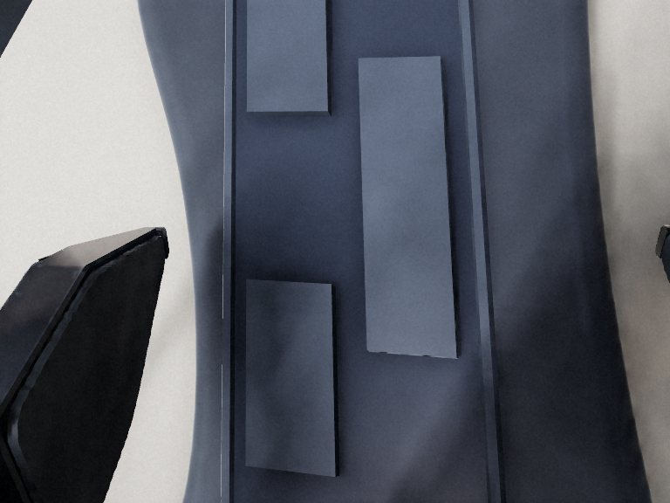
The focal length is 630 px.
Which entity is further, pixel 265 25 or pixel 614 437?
pixel 265 25

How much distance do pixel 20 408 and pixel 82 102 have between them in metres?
0.131

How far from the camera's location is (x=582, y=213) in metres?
0.106

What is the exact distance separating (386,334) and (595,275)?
35 millimetres

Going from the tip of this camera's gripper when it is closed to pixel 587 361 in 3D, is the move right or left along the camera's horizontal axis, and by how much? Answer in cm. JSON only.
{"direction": "right", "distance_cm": 2.7}

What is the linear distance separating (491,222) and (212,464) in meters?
0.065

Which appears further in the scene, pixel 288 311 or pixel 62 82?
pixel 62 82

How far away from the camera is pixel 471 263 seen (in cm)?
10.8

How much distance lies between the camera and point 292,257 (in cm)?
11.8

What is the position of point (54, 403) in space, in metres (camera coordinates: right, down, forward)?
(-0.030, 0.016, 0.068)

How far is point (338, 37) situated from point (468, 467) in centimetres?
8.4

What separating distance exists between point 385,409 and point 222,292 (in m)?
0.038

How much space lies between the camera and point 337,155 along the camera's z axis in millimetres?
121

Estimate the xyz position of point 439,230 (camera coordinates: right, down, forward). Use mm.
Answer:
(18, -4, 109)

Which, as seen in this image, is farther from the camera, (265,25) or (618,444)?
(265,25)

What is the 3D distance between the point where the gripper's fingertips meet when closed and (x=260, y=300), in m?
0.029

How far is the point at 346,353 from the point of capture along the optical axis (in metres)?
0.111

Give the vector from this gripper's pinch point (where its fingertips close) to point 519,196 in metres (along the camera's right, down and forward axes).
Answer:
(0.019, -0.008, 0.000)

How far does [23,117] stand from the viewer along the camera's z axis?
17.8 centimetres

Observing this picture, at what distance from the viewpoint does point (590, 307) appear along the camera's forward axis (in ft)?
0.334

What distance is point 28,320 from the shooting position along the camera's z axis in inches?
2.73

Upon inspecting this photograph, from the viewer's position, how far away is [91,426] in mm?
78

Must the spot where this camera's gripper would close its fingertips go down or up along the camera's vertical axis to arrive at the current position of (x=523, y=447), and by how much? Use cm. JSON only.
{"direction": "down", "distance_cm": 3.3}

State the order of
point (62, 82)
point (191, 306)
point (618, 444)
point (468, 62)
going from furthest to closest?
point (62, 82), point (191, 306), point (468, 62), point (618, 444)

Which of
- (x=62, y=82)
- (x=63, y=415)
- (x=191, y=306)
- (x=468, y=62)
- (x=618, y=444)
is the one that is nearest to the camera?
(x=63, y=415)

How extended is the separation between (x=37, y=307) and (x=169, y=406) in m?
0.078

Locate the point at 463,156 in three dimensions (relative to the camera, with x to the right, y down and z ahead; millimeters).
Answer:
(23, -17, 113)
